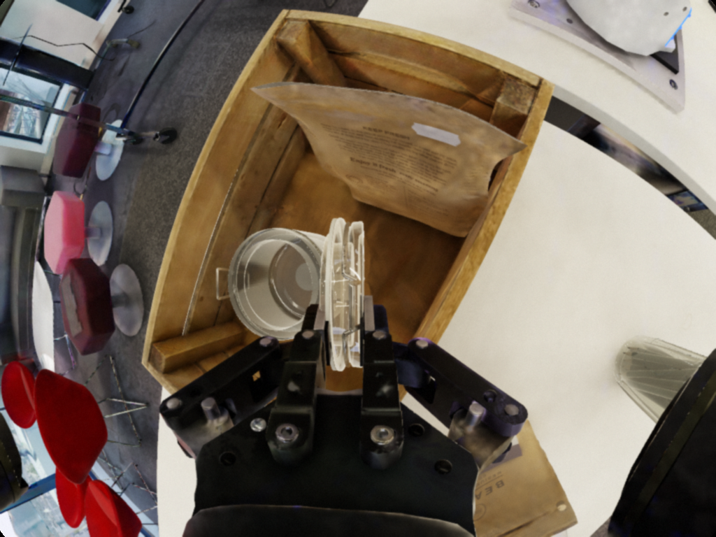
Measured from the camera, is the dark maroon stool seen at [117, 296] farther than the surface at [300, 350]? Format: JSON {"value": true}
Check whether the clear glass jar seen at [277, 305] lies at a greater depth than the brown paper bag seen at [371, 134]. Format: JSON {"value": true}
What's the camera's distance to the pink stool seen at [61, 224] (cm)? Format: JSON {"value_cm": 114.1}
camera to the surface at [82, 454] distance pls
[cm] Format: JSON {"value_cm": 97.3}
